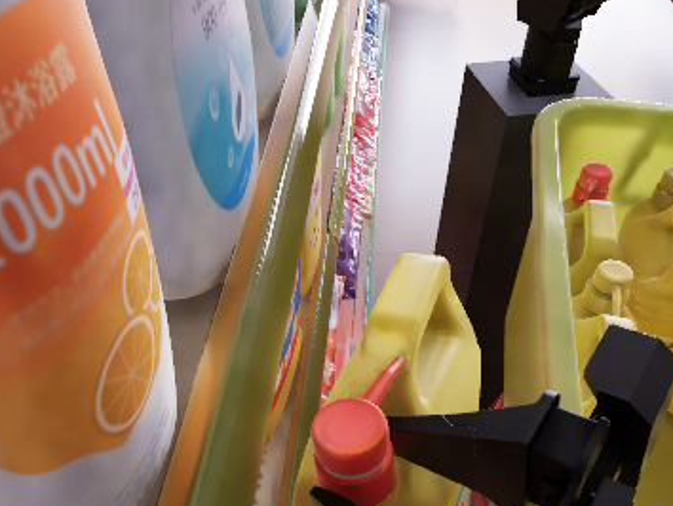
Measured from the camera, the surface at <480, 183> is 835 mm away.
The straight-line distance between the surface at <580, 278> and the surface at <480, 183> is 302 mm.
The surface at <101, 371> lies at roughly 134 mm from the camera.
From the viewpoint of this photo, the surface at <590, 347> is 486 mm away.
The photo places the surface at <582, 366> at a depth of 480 mm.
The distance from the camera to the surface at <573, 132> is 644 mm.
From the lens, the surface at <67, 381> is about 125 mm away.
